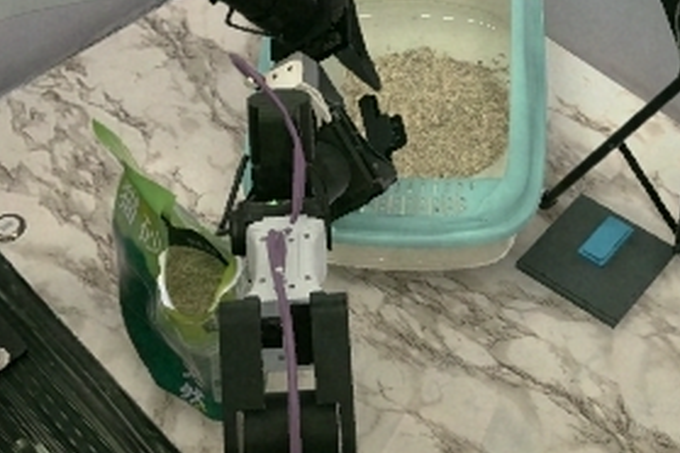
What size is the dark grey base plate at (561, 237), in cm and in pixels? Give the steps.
True span ≈ 12.7 cm
Edges: (548, 228), (646, 289)
Span in pixels = √((646 − 548)² + (289 − 228)²) = 115 px
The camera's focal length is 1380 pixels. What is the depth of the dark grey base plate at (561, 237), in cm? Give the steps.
Distance = focal length × true span ÷ span in pixels = 1380 × 12.7 ÷ 115 = 152.4 cm
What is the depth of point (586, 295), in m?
1.479
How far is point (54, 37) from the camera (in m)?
1.811
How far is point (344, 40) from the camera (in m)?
1.372
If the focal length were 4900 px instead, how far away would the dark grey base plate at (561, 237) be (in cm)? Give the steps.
Distance = focal length × true span ÷ span in pixels = 4900 × 12.7 ÷ 115 = 541.1 cm
